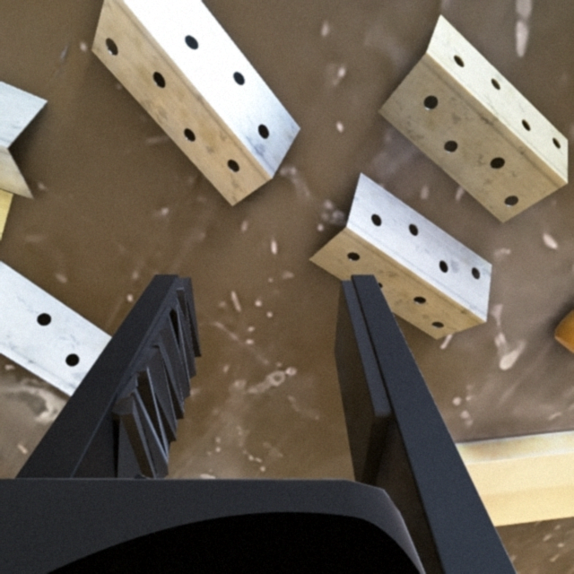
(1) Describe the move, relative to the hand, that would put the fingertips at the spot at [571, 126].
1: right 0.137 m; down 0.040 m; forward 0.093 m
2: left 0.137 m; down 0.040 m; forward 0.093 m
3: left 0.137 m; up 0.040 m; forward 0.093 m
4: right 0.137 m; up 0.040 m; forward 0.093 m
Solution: 4: right 0.137 m; up 0.040 m; forward 0.093 m
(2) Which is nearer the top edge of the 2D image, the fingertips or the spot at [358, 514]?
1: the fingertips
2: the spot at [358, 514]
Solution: 1: the fingertips
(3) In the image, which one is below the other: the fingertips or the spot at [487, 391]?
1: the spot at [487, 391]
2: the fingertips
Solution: 1: the spot at [487, 391]
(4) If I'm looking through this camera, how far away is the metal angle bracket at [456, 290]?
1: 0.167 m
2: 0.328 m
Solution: 1: 0.167 m
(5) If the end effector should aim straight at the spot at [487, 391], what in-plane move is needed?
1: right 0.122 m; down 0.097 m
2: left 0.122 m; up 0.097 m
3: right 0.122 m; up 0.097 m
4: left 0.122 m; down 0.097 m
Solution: 1: right 0.122 m; down 0.097 m
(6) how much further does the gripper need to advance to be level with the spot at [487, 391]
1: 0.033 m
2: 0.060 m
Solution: 2: 0.060 m
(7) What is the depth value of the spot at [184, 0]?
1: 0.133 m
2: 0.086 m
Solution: 1: 0.133 m
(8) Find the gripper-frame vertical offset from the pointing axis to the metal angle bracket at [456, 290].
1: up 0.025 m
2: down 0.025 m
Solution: 2: down 0.025 m
